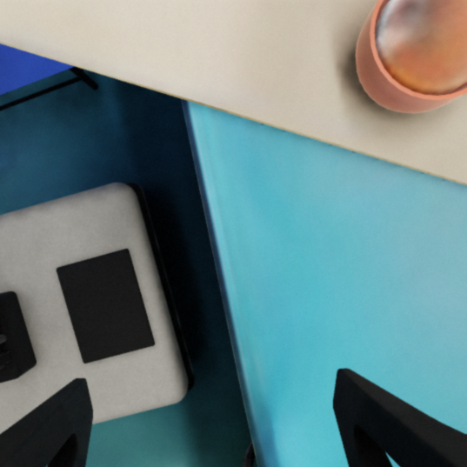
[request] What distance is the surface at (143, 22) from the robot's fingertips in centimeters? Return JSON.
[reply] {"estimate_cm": 18.7}
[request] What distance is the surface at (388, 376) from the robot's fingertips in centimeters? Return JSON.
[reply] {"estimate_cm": 14.3}
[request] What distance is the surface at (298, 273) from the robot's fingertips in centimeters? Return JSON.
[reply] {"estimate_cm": 11.5}
